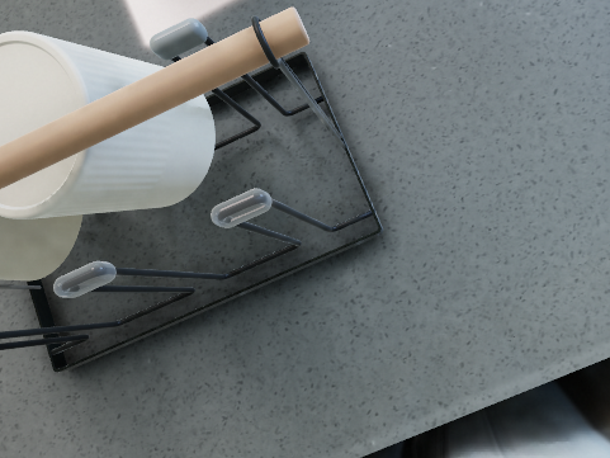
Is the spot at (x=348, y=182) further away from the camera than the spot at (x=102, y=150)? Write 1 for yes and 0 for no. 1
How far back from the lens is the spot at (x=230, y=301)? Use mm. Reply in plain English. 406 mm.
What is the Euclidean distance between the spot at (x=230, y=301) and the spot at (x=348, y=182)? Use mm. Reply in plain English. 106 mm or so.
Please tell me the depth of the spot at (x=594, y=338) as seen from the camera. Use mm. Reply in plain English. It's 356 mm away.
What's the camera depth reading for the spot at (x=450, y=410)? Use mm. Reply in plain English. That's 369 mm.
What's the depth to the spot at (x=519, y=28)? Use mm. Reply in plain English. 383 mm or so.
